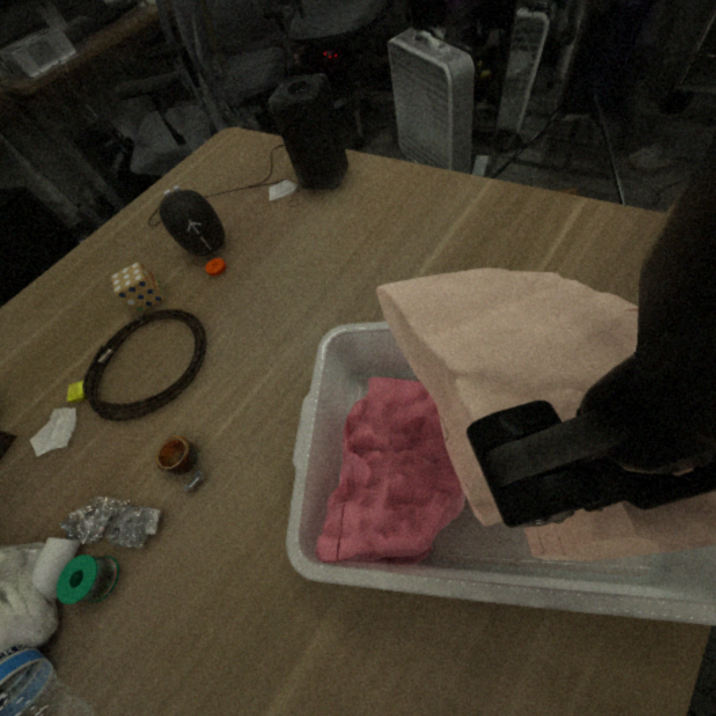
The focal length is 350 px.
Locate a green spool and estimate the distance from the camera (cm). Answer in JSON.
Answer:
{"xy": [96, 574], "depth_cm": 39.7}

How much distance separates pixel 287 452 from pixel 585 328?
0.382 meters

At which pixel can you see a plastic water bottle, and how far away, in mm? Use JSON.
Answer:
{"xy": [15, 707], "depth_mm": 328}

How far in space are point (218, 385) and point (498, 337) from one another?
474 mm

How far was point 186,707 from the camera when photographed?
34.0 cm

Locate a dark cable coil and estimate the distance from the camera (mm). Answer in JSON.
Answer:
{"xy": [104, 356], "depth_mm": 606}

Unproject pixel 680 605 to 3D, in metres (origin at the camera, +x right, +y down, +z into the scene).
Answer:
(0.221, 0.170, 0.229)

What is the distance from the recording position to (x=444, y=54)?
140.0 cm

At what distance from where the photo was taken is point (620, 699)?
0.911 feet

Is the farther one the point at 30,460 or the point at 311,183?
the point at 311,183

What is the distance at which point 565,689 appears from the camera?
0.288 metres

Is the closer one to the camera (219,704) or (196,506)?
(219,704)

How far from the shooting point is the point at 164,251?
2.471 ft

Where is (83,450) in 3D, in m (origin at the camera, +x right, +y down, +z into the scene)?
(-0.415, 0.139, 0.532)

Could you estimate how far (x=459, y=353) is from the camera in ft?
0.494

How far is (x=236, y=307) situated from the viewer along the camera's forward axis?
618 mm

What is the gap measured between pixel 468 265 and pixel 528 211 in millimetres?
149

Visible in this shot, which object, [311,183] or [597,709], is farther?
[311,183]

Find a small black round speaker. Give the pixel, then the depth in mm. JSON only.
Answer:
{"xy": [199, 215], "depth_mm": 641}

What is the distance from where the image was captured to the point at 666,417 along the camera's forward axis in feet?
0.209

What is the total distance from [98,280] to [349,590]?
77.7 centimetres
